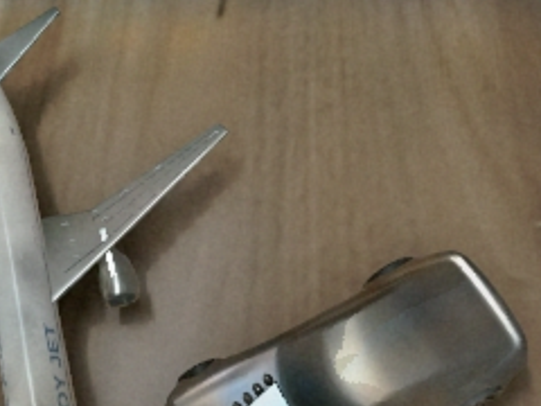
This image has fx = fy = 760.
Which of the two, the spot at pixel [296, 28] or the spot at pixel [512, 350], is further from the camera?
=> The spot at pixel [296, 28].
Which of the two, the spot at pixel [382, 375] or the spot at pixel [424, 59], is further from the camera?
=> The spot at pixel [424, 59].
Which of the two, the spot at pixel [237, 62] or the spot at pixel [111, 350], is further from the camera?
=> The spot at pixel [237, 62].
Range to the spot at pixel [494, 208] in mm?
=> ~224 millimetres.
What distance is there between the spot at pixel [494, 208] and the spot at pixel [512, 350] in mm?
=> ~50 millimetres.
